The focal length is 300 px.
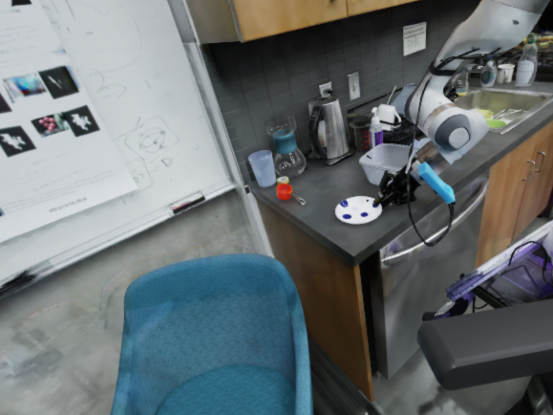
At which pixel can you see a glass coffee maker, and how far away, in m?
[287, 150], 1.140 m

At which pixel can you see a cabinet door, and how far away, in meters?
[537, 199], 1.543 meters

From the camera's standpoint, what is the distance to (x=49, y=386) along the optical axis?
4.319ft

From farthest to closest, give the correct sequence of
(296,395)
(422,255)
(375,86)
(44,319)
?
(375,86)
(44,319)
(422,255)
(296,395)

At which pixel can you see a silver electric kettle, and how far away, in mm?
(331,142), 1173 mm

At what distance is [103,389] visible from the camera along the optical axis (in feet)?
4.752

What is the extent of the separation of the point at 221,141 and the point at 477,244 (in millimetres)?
1139

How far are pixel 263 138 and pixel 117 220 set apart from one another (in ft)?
2.001

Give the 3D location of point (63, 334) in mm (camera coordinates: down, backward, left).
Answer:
(476, -1266, 792)

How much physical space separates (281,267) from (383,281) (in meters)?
0.311

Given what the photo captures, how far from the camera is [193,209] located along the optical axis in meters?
1.343

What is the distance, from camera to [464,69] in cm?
128.5

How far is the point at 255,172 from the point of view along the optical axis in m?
1.146

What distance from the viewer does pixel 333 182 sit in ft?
3.580

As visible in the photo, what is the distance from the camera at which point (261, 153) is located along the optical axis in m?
1.179

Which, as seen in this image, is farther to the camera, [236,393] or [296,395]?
[236,393]

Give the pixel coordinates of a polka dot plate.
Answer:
(345,208)

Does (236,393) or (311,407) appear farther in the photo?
(236,393)

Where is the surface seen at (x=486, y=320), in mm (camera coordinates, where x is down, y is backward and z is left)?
(90, -225, -168)

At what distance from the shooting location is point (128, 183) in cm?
112.0

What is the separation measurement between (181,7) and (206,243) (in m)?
0.915
